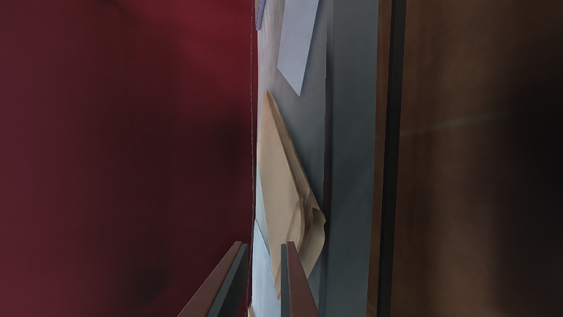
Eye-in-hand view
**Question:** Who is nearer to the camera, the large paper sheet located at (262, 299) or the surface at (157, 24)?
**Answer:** In the depth comparison of the large paper sheet located at (262, 299) and the surface at (157, 24), the closer one is the large paper sheet located at (262, 299).

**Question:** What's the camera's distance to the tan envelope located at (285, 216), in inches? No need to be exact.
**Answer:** The tan envelope located at (285, 216) appears at a camera distance of 6 inches.

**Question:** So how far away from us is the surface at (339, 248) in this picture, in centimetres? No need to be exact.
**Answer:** Looking through the camera, the surface at (339, 248) is about 13 centimetres away.

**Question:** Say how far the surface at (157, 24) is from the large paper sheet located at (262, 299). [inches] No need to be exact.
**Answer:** The distance separating the surface at (157, 24) and the large paper sheet located at (262, 299) is roughly 33 inches.

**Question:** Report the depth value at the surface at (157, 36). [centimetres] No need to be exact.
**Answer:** From the viewpoint of this photo, the surface at (157, 36) is 67 centimetres away.

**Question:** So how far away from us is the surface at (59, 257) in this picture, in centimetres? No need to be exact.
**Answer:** Seen from the camera, the surface at (59, 257) lies at a depth of 60 centimetres.

